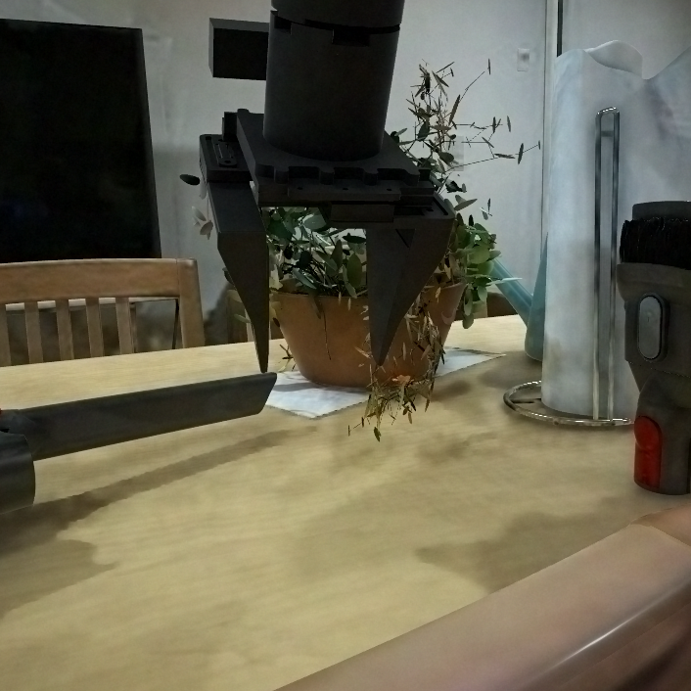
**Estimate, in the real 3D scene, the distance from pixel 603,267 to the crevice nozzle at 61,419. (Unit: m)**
0.390 meters

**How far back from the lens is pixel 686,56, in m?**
0.454 meters

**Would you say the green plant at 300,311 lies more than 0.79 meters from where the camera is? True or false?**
false

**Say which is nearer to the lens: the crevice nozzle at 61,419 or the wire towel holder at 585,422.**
the crevice nozzle

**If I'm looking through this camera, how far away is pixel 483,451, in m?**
0.473 meters

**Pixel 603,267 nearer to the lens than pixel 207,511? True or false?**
false

